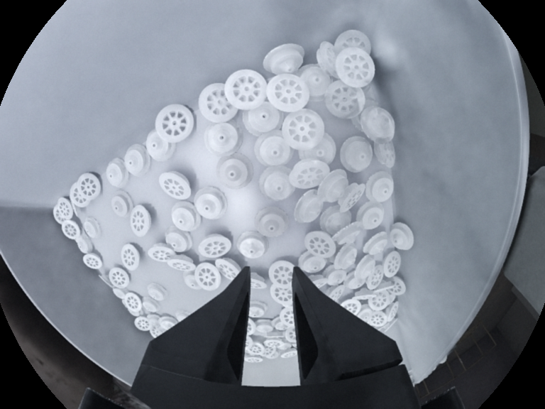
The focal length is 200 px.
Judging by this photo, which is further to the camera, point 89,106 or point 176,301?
point 176,301

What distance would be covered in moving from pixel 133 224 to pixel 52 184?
0.359 feet

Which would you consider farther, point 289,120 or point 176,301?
point 176,301

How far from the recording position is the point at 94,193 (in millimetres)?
141

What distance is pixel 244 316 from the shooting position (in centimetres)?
9.1

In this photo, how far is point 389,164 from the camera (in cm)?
12.5

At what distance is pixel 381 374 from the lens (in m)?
0.031

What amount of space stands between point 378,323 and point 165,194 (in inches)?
11.43

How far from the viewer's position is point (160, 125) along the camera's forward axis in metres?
0.116

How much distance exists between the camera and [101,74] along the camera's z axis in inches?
2.51

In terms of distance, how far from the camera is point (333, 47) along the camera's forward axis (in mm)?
102

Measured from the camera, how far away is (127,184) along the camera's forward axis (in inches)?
5.82

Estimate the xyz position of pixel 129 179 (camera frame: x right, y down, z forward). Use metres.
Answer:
(-0.128, -0.023, 0.146)

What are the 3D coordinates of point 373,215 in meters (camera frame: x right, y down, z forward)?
(0.085, 0.009, 0.152)

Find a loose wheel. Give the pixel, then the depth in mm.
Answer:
(171, 185), 137 mm

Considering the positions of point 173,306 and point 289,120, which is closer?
point 289,120

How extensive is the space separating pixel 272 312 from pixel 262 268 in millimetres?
73

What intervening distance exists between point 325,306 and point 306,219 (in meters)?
0.084
